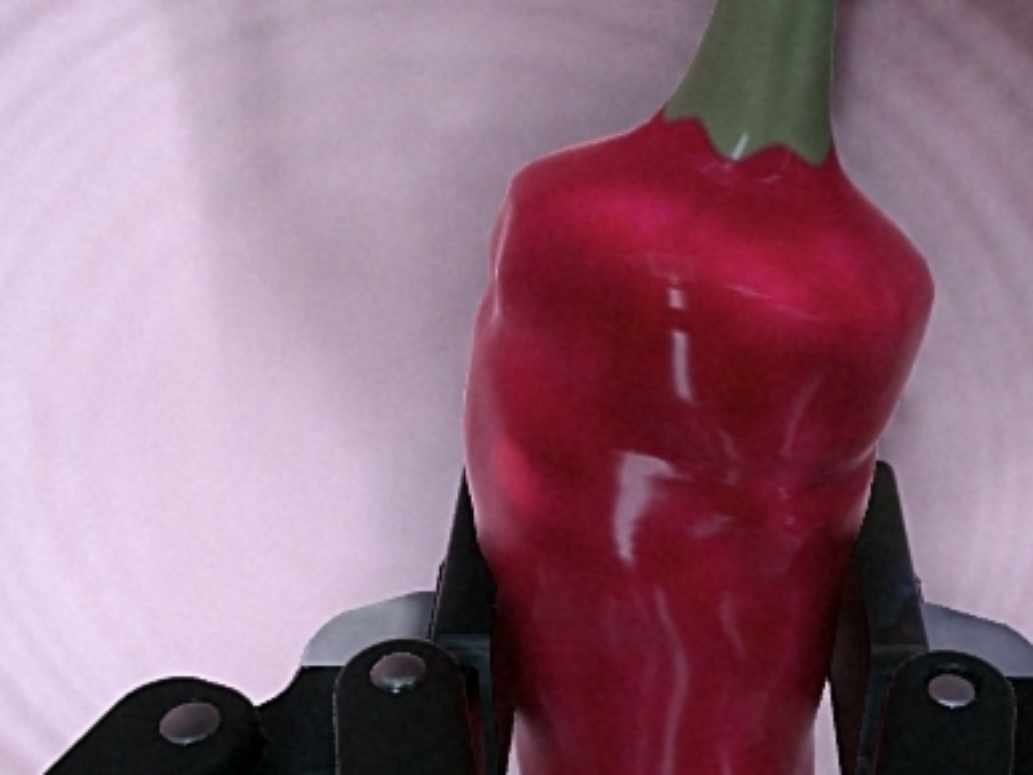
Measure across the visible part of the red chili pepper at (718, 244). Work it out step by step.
Actual size ≈ 4.0 cm
Edge pixels: (511, 180), (931, 310)
Size in the image = √((931 - 511)² + (310 - 180)²) = 440 px
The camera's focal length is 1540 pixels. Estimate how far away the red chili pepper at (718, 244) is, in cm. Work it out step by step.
Depth = focal length · actual size / size in the image = 1540 · 4.0 / 440 = 14.0 cm
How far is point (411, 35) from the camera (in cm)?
16.7
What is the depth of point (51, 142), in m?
0.172
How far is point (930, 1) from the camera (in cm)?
15.7
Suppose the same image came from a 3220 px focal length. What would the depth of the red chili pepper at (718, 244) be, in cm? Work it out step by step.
Depth = focal length · actual size / size in the image = 3220 · 4.0 / 440 = 29.3 cm
